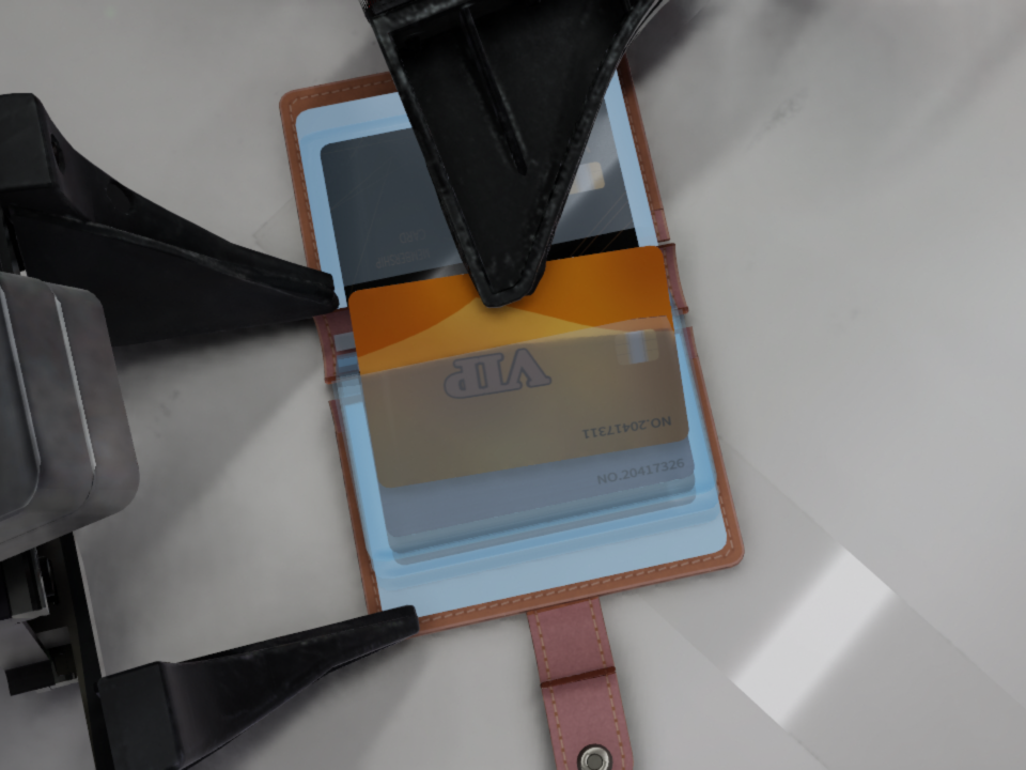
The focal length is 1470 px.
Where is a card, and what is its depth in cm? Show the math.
Pixel: (591, 282)
Edge pixels: (353, 332), (667, 288)
Apparent size = sqrt((667 - 353)^2 + (332 - 288)^2) = 317 px
Real size: about 8.5 cm
Distance = focal length * real size / apparent size = 1470 * 8.5 / 317 = 39.4 cm
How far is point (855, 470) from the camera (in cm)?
41.9
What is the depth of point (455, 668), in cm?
40.4
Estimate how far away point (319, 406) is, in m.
0.42
